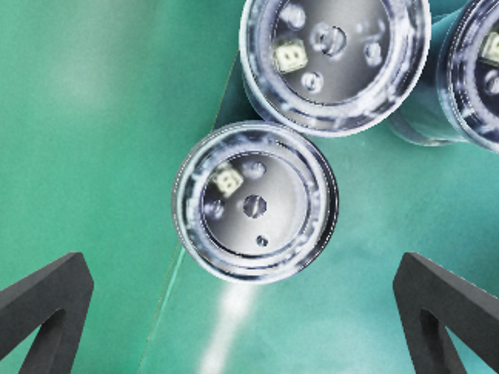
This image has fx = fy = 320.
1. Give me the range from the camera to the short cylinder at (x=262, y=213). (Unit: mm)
approx. 139 millimetres
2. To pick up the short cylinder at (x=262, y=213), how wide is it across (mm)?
approx. 71 millimetres
